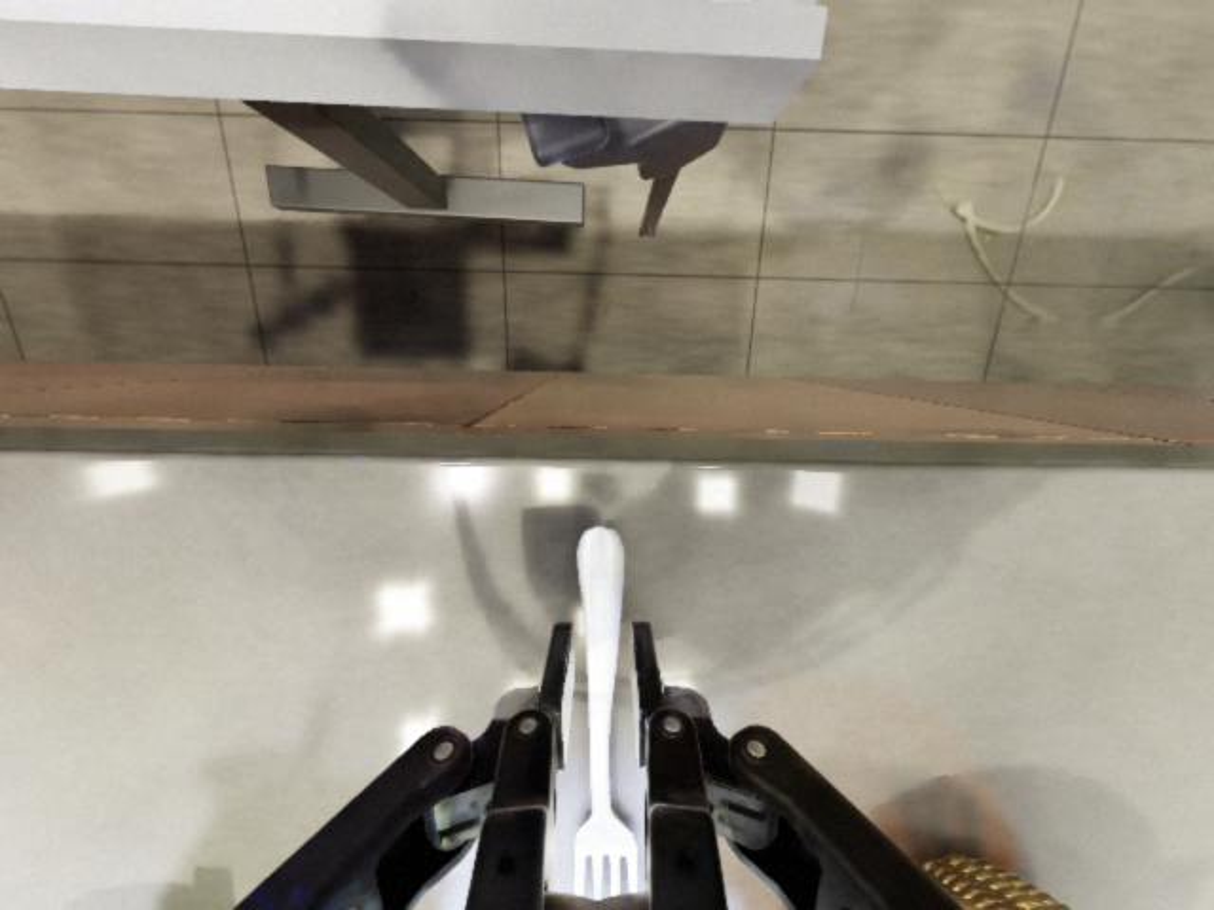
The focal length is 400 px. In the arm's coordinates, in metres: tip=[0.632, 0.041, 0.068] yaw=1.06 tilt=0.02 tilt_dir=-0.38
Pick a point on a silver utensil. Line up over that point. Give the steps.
Silver utensil: pixel (596, 605)
Going straight down, the gripper lands at: (602, 634)
Offset right in the picture ≈ -0.002 m
Offset up in the picture ≈ 0.012 m
Picture right, in the arm's axes = (cos(yaw), sin(yaw)) = (cos(1.06), sin(1.06)) = (0.489, 0.872)
Picture up, in the arm's axes = (-sin(yaw), cos(yaw)) = (-0.872, 0.489)
Move = offset right · picture right + offset up · picture up = -0.002 · (0.489, 0.872) + 0.012 · (-0.872, 0.489) = (-0.011, 0.004) m
Goal = tip + move = (0.632, 0.041) + (-0.011, 0.004) = (0.621, 0.045) m
Distance to move = √((-0.011)² + 0.004²) = 0.012 m
Already lined up (within 0.02 m)? 0.012 < 0.02, so yes
